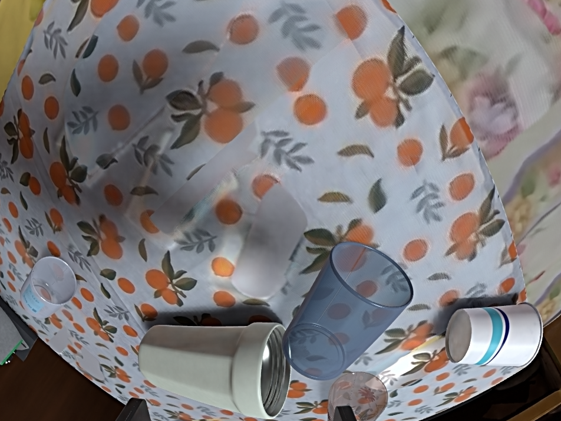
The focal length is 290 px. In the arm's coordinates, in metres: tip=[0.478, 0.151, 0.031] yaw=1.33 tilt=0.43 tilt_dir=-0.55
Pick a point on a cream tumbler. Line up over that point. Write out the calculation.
Cream tumbler: at (199, 364)
Spot straight below the gripper: (272, 260)
Error right in the picture ≈ -0.051 m
Error up in the picture ≈ -0.071 m
Picture right, in the arm's axes = (cos(yaw), sin(yaw)) = (cos(1.33), sin(1.33)) = (0.238, 0.971)
Picture up, in the arm's axes = (-sin(yaw), cos(yaw)) = (-0.971, 0.238)
Move = error right × picture right + error up × picture up = -0.051 × (0.238, 0.971) + (-0.071) × (-0.971, 0.238) = (0.057, -0.066) m
Goal = tip + move = (0.478, 0.151) + (0.057, -0.066) = (0.535, 0.085) m
Length of the move = √(0.057² + (-0.066)²) = 0.087 m
Lined up already (within 0.02 m)? 0.087 ≥ 0.02, so no
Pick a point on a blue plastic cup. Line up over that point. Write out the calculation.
Blue plastic cup: at (333, 342)
Spot straight below the gripper: (272, 260)
Error right in the picture ≈ 0.049 m
Error up in the picture ≈ -0.021 m
Picture right, in the arm's axes = (cos(yaw), sin(yaw)) = (cos(1.33), sin(1.33)) = (0.238, 0.971)
Picture up, in the arm's axes = (-sin(yaw), cos(yaw)) = (-0.971, 0.238)
Move = error right × picture right + error up × picture up = 0.049 × (0.238, 0.971) + (-0.021) × (-0.971, 0.238) = (0.032, 0.043) m
Goal = tip + move = (0.478, 0.151) + (0.032, 0.043) = (0.510, 0.194) m
Length of the move = √(0.032² + 0.043²) = 0.054 m
Lined up already (within 0.02 m)? 0.054 ≥ 0.02, so no
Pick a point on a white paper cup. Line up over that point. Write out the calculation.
White paper cup: at (513, 345)
Spot straight below the gripper: (272, 260)
Error right in the picture ≈ 0.227 m
Error up in the picture ≈ -0.050 m
Picture right, in the arm's axes = (cos(yaw), sin(yaw)) = (cos(1.33), sin(1.33)) = (0.238, 0.971)
Picture up, in the arm's axes = (-sin(yaw), cos(yaw)) = (-0.971, 0.238)
Move = error right × picture right + error up × picture up = 0.227 × (0.238, 0.971) + (-0.050) × (-0.971, 0.238) = (0.103, 0.209) m
Goal = tip + move = (0.478, 0.151) + (0.103, 0.209) = (0.581, 0.360) m
Length of the move = √(0.103² + 0.209²) = 0.233 m
Lined up already (within 0.02 m)? 0.233 ≥ 0.02, so no
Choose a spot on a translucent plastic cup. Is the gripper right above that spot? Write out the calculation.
Translucent plastic cup: at (42, 278)
Spot straight below the gripper: (272, 260)
Error right in the picture ≈ -0.302 m
Error up in the picture ≈ -0.077 m
Picture right, in the arm's axes = (cos(yaw), sin(yaw)) = (cos(1.33), sin(1.33)) = (0.238, 0.971)
Picture up, in the arm's axes = (-sin(yaw), cos(yaw)) = (-0.971, 0.238)
Move = error right × picture right + error up × picture up = -0.302 × (0.238, 0.971) + (-0.077) × (-0.971, 0.238) = (0.003, -0.312) m
Goal = tip + move = (0.478, 0.151) + (0.003, -0.312) = (0.481, -0.161) m
Length of the move = √(0.003² + (-0.312)²) = 0.312 m
Lined up (within 0.02 m)? 0.312 ≥ 0.02, so no
